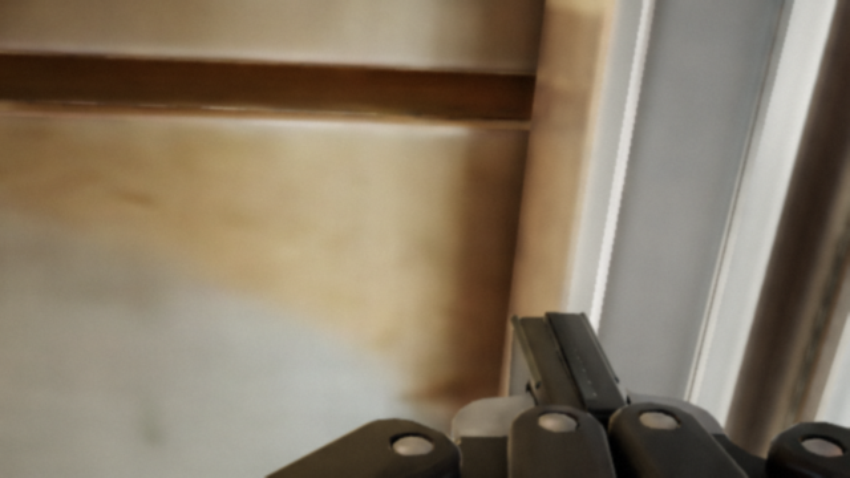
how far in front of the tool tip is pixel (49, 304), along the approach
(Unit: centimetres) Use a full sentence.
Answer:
The gripper's remaining advance to be level with pixel (49, 304) is 10.5 cm.
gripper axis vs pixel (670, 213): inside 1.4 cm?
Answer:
nope
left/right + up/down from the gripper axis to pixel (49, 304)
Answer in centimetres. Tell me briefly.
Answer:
Shift 11.7 cm to the left and 2.7 cm down.
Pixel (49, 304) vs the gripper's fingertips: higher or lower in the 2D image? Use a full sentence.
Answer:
In the 2D image, pixel (49, 304) appears higher than the gripper's fingertips.
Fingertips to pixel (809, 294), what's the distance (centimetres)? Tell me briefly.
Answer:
Pixel (809, 294) sits 8.1 cm from the gripper's fingertips.
